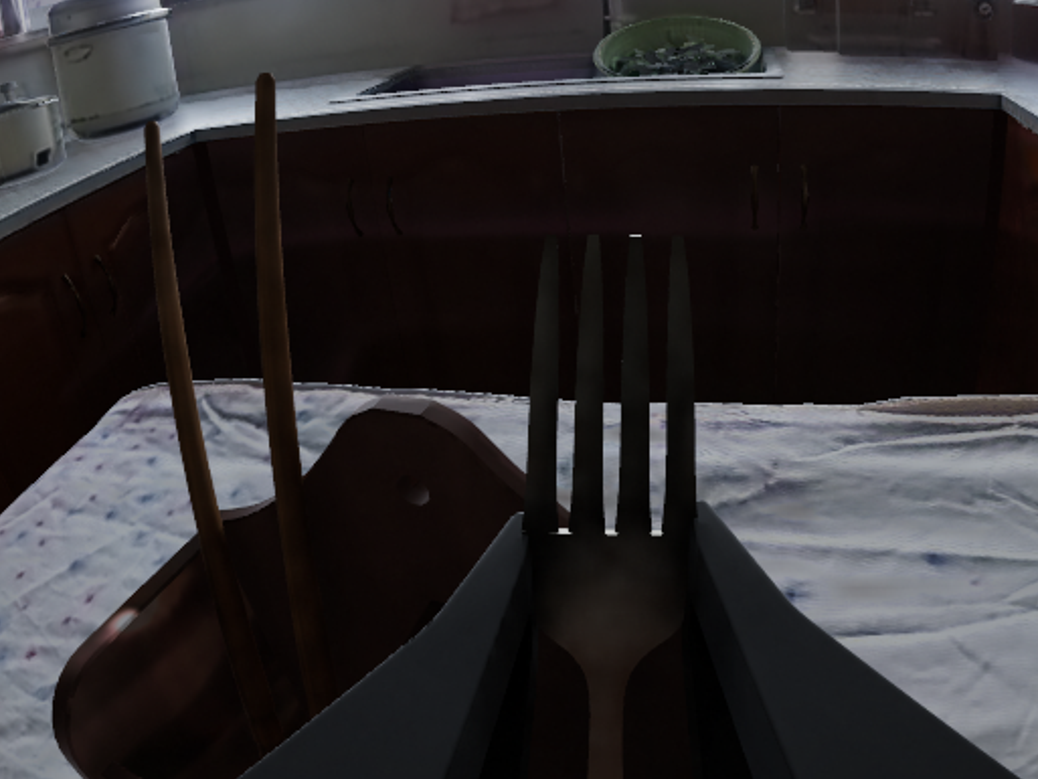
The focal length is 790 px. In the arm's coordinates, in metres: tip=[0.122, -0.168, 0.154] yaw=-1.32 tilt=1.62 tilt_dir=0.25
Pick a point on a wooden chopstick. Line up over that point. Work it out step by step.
Wooden chopstick: at (296, 557)
Going straight down, the gripper lands: below the image
Gap right in the image: about -0.066 m
Gap up in the image: about 0.026 m
Image right, in the arm's axes = (cos(yaw), sin(yaw)) = (cos(-1.32), sin(-1.32)) = (0.248, -0.969)
Image up, in the arm's axes = (-sin(yaw), cos(yaw)) = (0.969, 0.248)
Move = gap right * image right + gap up * image up = -0.066 * (0.248, -0.969) + 0.026 * (0.969, 0.248) = (0.009, 0.070) m
Target = tip + move = (0.122, -0.168) + (0.009, 0.070) = (0.131, -0.098) m
Length of the move = sqrt(0.009^2 + 0.070^2) = 0.071 m
Lined up before moving (within 0.02 m)? 0.071 >= 0.02, so no
